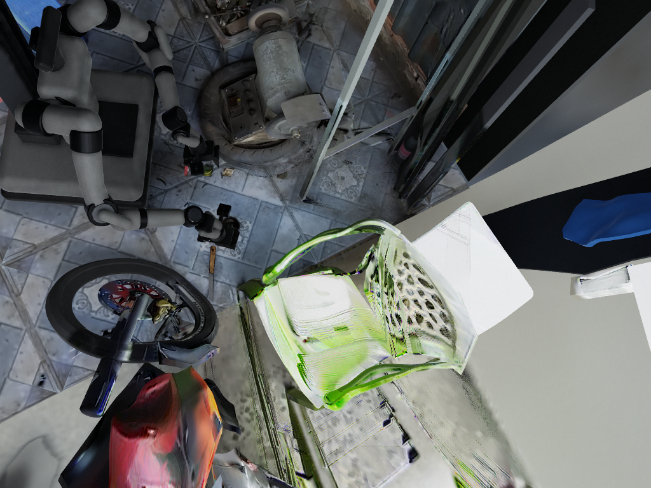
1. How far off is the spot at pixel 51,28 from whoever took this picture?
Around 169 cm
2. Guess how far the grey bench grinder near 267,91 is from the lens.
Around 213 cm
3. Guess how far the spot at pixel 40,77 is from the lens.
Around 180 cm
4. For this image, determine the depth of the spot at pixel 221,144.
Around 241 cm
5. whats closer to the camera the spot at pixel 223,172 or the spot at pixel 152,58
The spot at pixel 152,58
